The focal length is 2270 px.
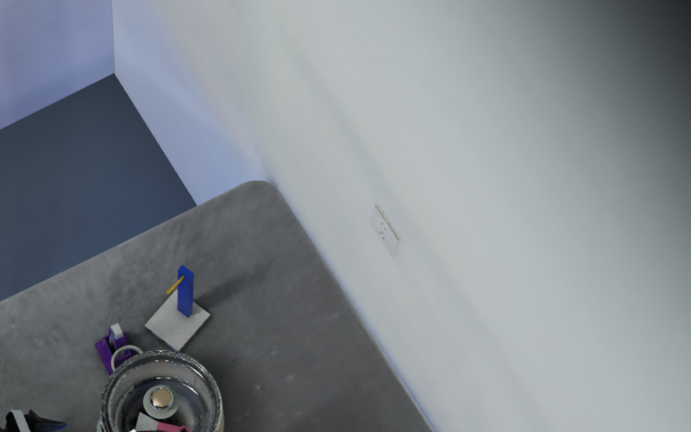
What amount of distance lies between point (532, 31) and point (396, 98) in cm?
69.9

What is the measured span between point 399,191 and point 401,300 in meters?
0.38

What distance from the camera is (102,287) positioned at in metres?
4.73

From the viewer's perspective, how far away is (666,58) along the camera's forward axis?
2866mm

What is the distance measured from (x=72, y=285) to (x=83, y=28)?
0.95m

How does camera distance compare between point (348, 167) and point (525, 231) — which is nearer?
point (525, 231)

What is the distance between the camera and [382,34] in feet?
12.44

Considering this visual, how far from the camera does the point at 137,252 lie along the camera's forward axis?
15.655ft

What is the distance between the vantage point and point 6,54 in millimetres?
5361

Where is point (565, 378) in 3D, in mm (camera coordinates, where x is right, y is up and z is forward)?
(367, -272, 3792)

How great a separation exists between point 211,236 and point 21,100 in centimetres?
101.7

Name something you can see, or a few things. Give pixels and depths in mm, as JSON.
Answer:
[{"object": "clear glass lid", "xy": [156, 402], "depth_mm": 4444}, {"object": "stand", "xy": [172, 320], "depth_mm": 4704}]

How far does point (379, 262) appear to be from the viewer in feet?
14.60

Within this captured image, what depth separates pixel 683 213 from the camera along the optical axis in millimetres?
3045

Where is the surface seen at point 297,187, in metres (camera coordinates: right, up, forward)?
(-0.100, 0.059, 4.727)

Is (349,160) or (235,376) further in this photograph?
(235,376)

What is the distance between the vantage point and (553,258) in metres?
3.57

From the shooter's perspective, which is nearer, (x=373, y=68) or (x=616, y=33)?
(x=616, y=33)
